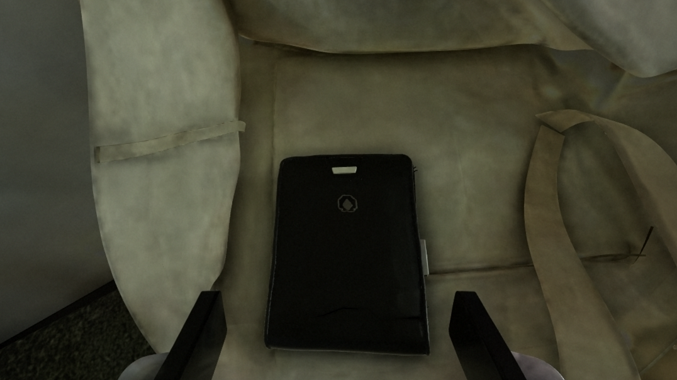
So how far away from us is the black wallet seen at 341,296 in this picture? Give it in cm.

It's roughly 16.7 cm from the lens.

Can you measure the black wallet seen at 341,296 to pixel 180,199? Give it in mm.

approx 96 mm

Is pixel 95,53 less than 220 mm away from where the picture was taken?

yes

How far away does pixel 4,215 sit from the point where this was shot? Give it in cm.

About 53.7 cm from the camera.

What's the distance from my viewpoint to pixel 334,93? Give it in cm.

Maybe 25.5 cm.

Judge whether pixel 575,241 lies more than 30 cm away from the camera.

no

